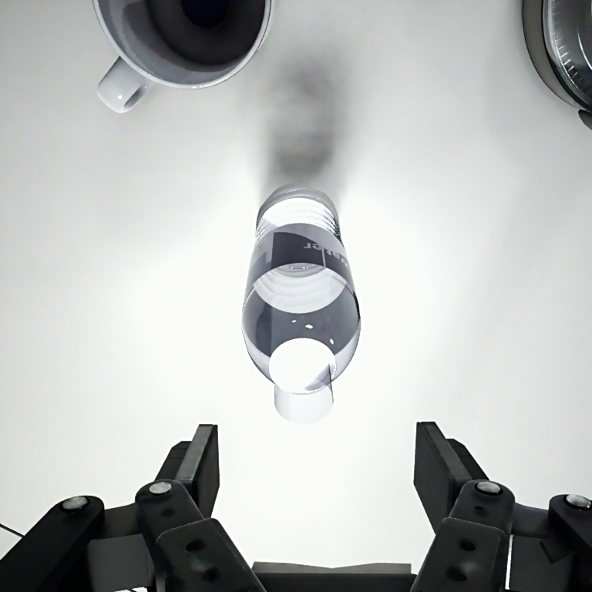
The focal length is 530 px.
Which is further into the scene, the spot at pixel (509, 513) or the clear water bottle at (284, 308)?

the clear water bottle at (284, 308)

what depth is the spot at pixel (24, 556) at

10.6 centimetres

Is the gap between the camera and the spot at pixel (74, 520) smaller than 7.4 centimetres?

no

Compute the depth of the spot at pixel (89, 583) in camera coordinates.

11.9 centimetres

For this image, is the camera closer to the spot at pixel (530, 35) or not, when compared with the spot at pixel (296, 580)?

no

